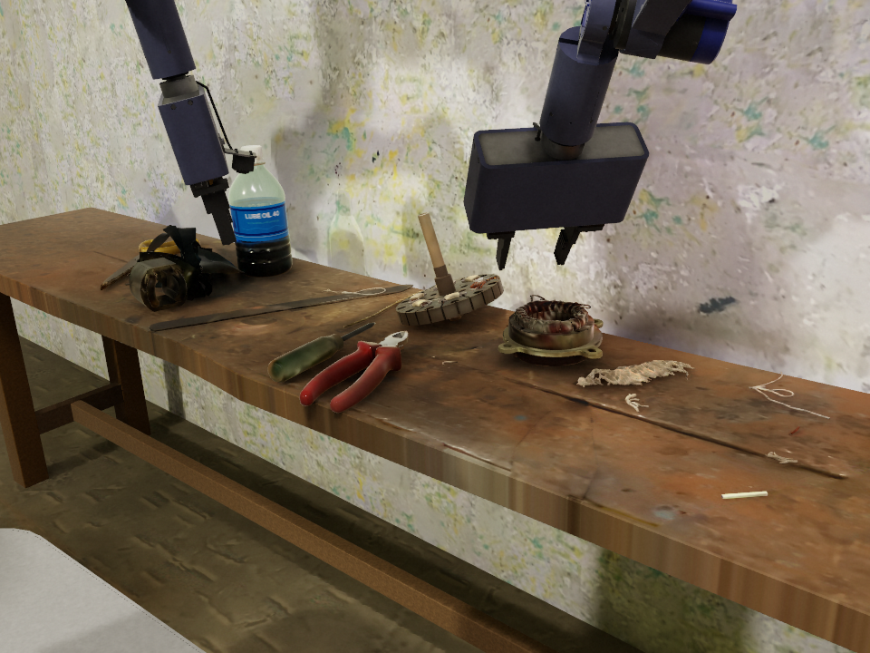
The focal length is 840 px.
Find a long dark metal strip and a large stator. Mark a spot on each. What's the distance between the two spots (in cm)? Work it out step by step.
Long dark metal strip: at (319, 300), depth ≈ 109.8 cm
Large stator: at (533, 324), depth ≈ 87.4 cm
Difference across the image ≈ 25.8 cm
Depth difference = 109.8 − 87.4 = 22.4 cm
Total distance = √(difference across the image² + depth difference²) = √(25.8² + 22.4²) = 34.2 cm
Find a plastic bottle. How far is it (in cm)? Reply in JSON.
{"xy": [265, 236], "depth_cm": 118.7}
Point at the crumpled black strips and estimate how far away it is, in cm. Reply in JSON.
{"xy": [193, 278], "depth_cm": 113.2}
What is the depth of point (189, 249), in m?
1.204
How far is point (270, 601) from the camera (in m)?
1.269
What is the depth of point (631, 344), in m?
0.934
